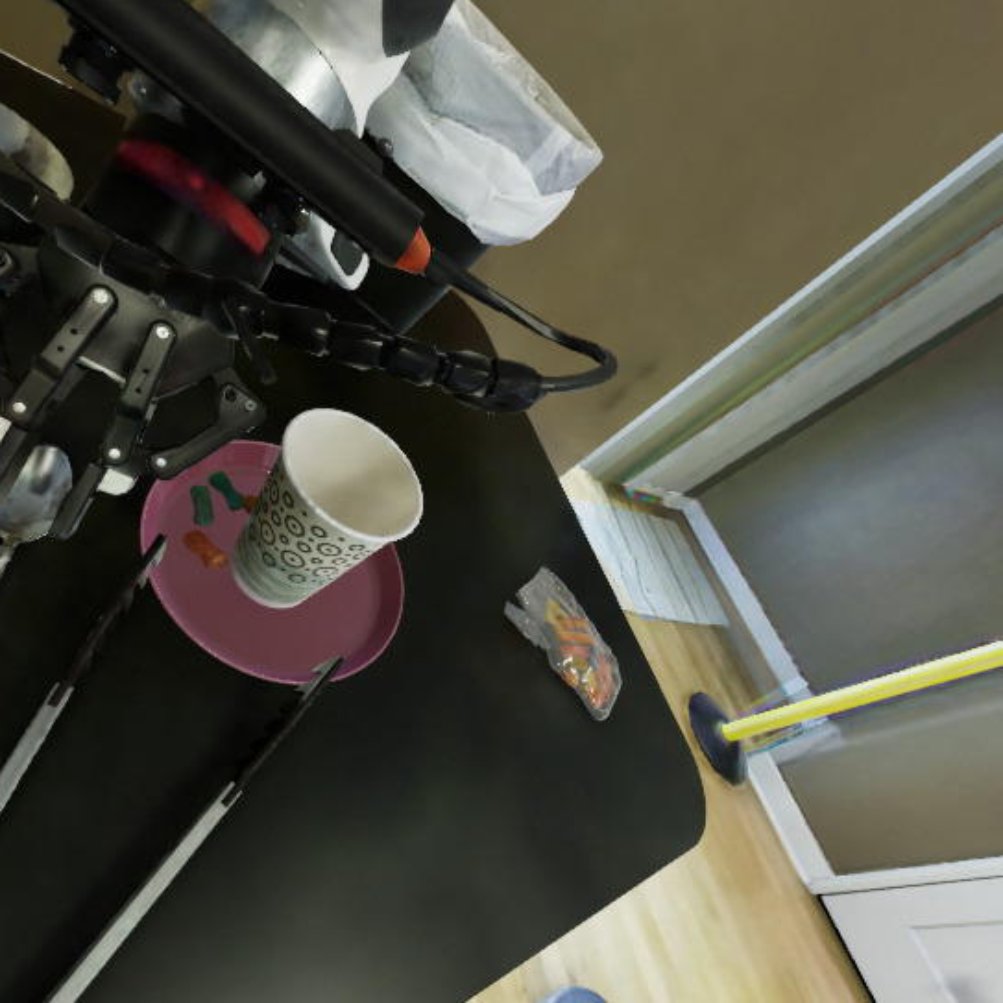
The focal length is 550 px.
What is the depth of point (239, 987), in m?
0.248
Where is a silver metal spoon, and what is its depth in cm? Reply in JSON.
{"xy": [45, 483], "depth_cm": 30.8}
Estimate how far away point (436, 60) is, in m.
0.366
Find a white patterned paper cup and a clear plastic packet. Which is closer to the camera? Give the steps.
White patterned paper cup: pixel (305, 523), depth: about 28.2 cm
Clear plastic packet: pixel (579, 652), depth: about 51.1 cm
Depths: 28.2 < 51.1
Answer: white patterned paper cup
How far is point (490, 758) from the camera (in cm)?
40.7
